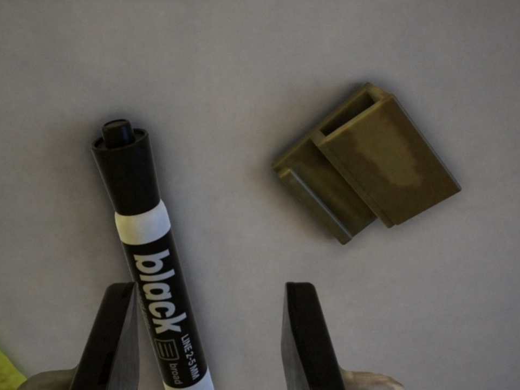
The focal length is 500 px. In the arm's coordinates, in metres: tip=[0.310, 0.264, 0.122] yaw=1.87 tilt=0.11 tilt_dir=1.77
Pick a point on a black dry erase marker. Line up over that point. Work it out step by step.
Black dry erase marker: at (153, 265)
Going straight down, the gripper lands at: (195, 205)
Offset right in the image: about -0.015 m
Offset up in the image: about -0.012 m
Image right, in the arm's axes = (cos(yaw), sin(yaw)) = (cos(1.87), sin(1.87)) = (-0.295, 0.956)
Image up, in the arm's axes = (-sin(yaw), cos(yaw)) = (-0.956, -0.295)
Move = offset right * image right + offset up * image up = -0.015 * (-0.295, 0.956) + (-0.012) * (-0.956, -0.295) = (0.016, -0.011) m
Target = tip + move = (0.310, 0.264) + (0.016, -0.011) = (0.326, 0.253) m
Length of the move = sqrt(0.016^2 + (-0.011)^2) = 0.019 m
Lined up to begin with (within 0.02 m)? 0.019 < 0.02, so yes
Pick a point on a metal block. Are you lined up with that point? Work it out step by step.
Metal block: at (392, 171)
Going straight down, the gripper lands at: (195, 205)
Offset right in the image: about 0.063 m
Offset up in the image: about 0.016 m
Image right, in the arm's axes = (cos(yaw), sin(yaw)) = (cos(1.87), sin(1.87)) = (-0.295, 0.956)
Image up, in the arm's axes = (-sin(yaw), cos(yaw)) = (-0.956, -0.295)
Move = offset right * image right + offset up * image up = 0.063 * (-0.295, 0.956) + 0.016 * (-0.956, -0.295) = (-0.034, 0.056) m
Target = tip + move = (0.310, 0.264) + (-0.034, 0.056) = (0.276, 0.320) m
Length of the move = sqrt((-0.034)^2 + 0.056^2) = 0.066 m
Lined up (within 0.02 m)? 0.066 >= 0.02, so no
